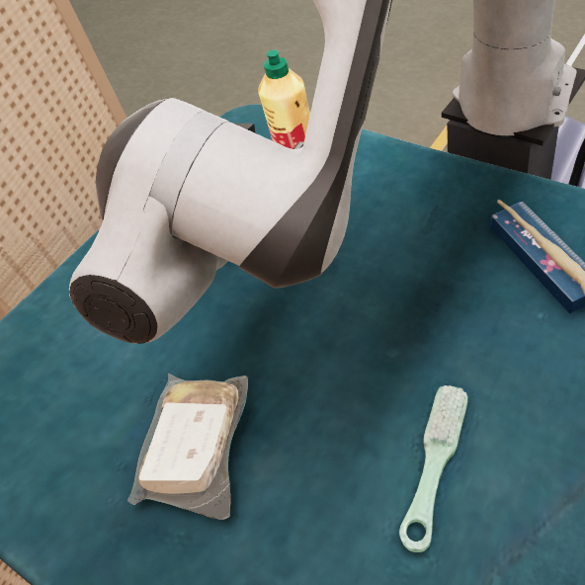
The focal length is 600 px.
- What is the true 3D distance from the spot at pixel x=123, y=381 to the clear plastic package @ x=177, y=435?
- 133 mm.
- Need to know how much deeper the spot at pixel x=125, y=336 is than the spot at pixel x=351, y=122.
- 75 mm.
- Estimate the distance from the camera to the clear plastic package @ x=177, y=435.
- 649 mm.
- What's farther from the viewpoint: the spot at pixel x=53, y=3 or the spot at pixel x=448, y=479?
- The spot at pixel x=53, y=3.
- distance the spot at pixel x=351, y=122 and the spot at pixel x=74, y=386
- 515 mm.
- how far away is the spot at pixel x=123, y=381 from the camera in this shot
- 747 mm.
